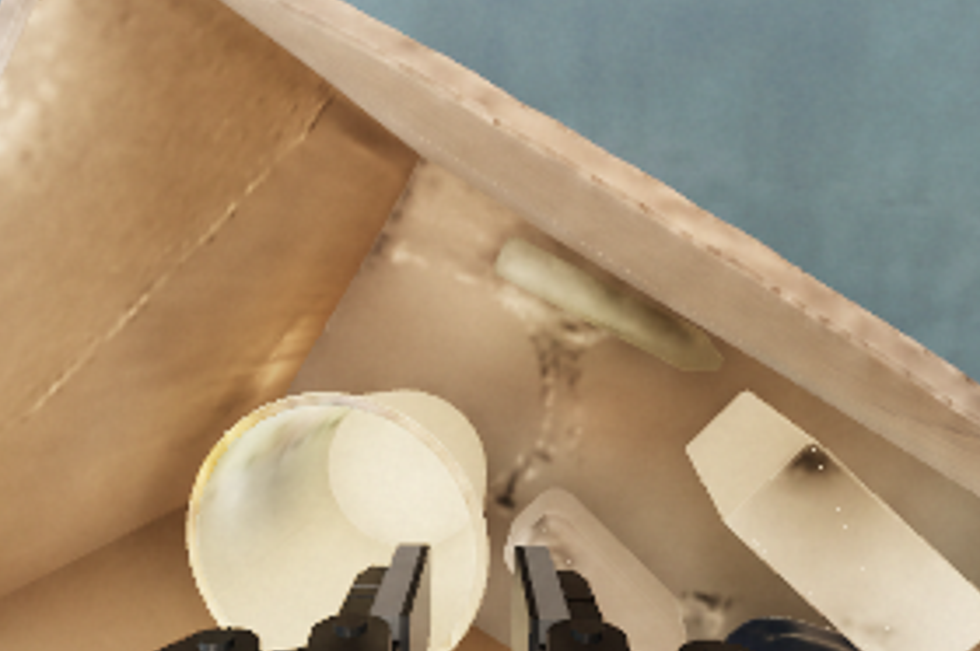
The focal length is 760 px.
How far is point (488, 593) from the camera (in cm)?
25.3
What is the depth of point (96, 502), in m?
0.17
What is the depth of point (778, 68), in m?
0.22
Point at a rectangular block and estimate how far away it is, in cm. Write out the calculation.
Position in the image: (824, 505)
Edges: (794, 588), (878, 497)
Apparent size = √((878 - 794)² + (588 - 497)²) = 124 px
True size ≈ 2.6 cm
Depth = focal length × true size / apparent size = 760 × 2.6 / 124 = 15.9 cm
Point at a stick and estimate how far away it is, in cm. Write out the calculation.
Position in the image: (624, 306)
Edges: (500, 252), (720, 364)
Apparent size = √((720 - 500)² + (364 - 252)²) = 247 px
True size ≈ 7.2 cm
Depth = focal length × true size / apparent size = 760 × 7.2 / 247 = 22.2 cm
